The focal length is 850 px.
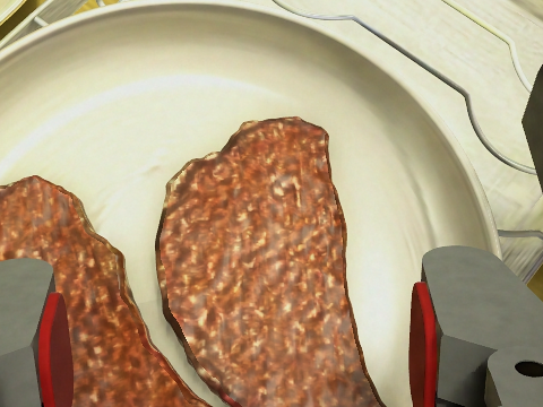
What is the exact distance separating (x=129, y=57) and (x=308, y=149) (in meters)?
0.080

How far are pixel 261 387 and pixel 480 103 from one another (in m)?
0.219

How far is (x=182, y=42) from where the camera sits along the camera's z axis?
0.331m

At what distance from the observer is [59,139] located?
32.4 centimetres

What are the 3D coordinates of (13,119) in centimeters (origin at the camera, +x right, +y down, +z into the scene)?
(-9.8, -3.2, 32.0)

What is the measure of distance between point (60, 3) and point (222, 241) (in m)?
0.139

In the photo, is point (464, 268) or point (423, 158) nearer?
point (464, 268)

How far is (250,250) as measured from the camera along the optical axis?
11.69 inches

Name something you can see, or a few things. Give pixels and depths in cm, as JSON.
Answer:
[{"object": "red steak", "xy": [272, 198], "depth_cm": 30.4}]

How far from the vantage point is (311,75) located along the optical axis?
330 millimetres

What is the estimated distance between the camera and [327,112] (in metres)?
0.331

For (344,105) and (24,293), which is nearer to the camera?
(24,293)

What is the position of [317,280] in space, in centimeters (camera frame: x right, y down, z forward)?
(1.6, 2.7, 29.3)

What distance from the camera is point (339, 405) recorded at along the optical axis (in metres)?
0.275

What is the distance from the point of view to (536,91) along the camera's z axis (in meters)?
0.257

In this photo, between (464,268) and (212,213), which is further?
(212,213)

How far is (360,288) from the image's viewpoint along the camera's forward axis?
30.8cm

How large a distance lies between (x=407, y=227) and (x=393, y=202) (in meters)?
0.011
